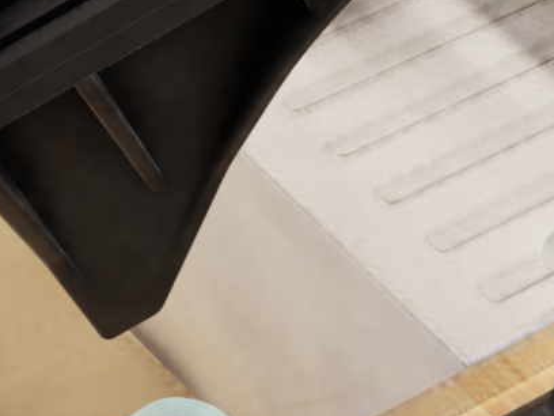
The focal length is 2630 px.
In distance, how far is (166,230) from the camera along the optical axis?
1.509ft

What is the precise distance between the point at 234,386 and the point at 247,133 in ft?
0.706

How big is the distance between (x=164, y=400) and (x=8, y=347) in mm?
104

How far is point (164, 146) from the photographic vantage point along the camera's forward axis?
44.6 centimetres

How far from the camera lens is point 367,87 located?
615mm

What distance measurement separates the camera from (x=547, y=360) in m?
0.554

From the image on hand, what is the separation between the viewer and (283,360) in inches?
24.56

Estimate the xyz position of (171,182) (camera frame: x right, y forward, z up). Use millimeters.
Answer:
(-18, 453, 4)

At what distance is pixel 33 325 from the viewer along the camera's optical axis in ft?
2.254

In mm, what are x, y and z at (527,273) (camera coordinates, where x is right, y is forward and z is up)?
(54, 572, -14)

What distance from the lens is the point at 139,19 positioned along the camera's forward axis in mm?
404

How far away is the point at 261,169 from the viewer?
59.4cm

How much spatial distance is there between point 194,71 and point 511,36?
207 mm

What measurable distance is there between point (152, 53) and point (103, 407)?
9.75 inches

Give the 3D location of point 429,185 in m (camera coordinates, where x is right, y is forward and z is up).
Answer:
(0.034, 0.591, 0.005)

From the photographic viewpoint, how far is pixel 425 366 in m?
0.567
